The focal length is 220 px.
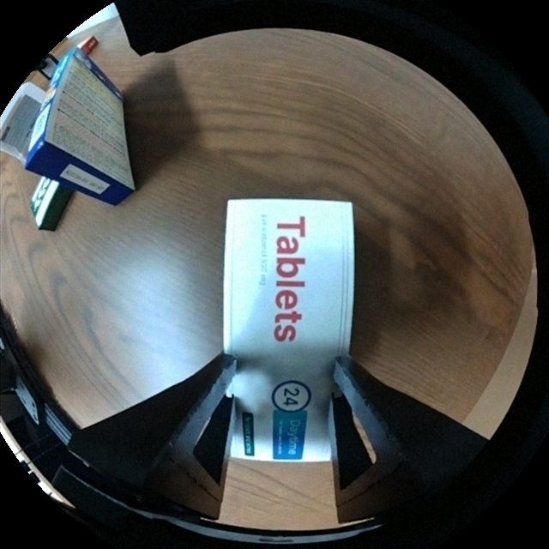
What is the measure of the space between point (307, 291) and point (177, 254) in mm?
115

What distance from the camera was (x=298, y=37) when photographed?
5.83 inches

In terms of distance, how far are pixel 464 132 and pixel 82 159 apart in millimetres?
352

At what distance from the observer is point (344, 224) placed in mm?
78

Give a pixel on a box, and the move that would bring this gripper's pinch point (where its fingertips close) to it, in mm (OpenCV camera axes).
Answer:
(90,135), offset (-142, -141, 2)

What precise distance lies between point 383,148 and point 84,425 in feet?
1.522

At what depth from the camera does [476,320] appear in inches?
5.56

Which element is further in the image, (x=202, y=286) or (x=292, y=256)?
(x=202, y=286)

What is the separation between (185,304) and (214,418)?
97 millimetres

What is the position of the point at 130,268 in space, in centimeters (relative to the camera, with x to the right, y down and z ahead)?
(-12.0, -0.5, 15.5)

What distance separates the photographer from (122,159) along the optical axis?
14.1cm

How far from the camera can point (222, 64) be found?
152mm

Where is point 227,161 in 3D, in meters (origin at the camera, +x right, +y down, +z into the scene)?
(-0.036, -0.087, 0.151)

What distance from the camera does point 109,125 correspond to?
125 millimetres

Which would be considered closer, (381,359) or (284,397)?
(284,397)

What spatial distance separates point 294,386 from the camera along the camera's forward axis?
0.255ft

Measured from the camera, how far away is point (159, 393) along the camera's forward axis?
0.047 m
